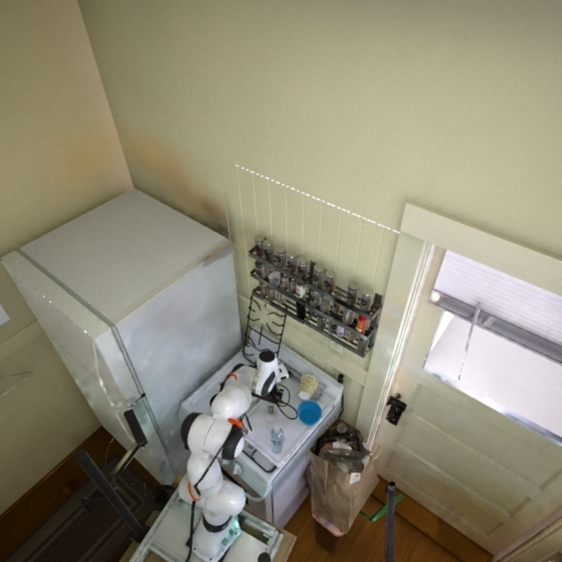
[request] Give me the depth of the freezer door seen at (66, 311). (in meters) Tell me briefly.
[reply] That's 1.67 metres.
[request] Tell me which of the spot at pixel (548, 31) and the blue bowl seen at (309, 416) sits nearer to the lens. Tell me briefly.
[reply] The spot at pixel (548, 31), I think.
[request] Please give distance of the blue bowl seen at (309, 416) from the brown paper bag seen at (328, 502). (in meters) Tell me briefly.
[reply] Approximately 0.42 metres.
